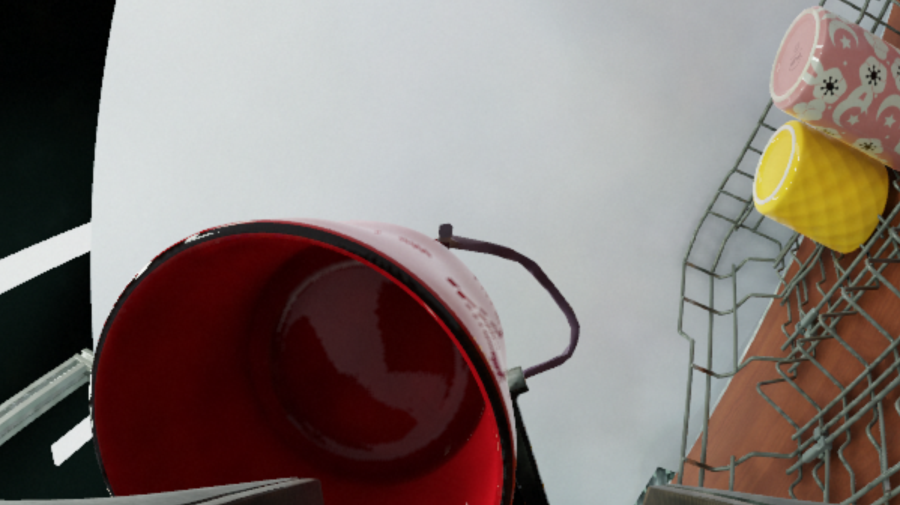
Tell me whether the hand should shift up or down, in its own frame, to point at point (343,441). It's down.
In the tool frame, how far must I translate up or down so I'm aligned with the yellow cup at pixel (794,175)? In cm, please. The gripper should go 3.2 centimeters down.
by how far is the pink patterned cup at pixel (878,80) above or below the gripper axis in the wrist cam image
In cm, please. Jog 5.0 centimeters up.
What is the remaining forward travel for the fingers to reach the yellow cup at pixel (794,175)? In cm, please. 31.7 centimeters.
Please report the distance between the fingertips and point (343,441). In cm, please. Looks like 11.2 centimeters.
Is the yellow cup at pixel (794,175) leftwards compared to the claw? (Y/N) N
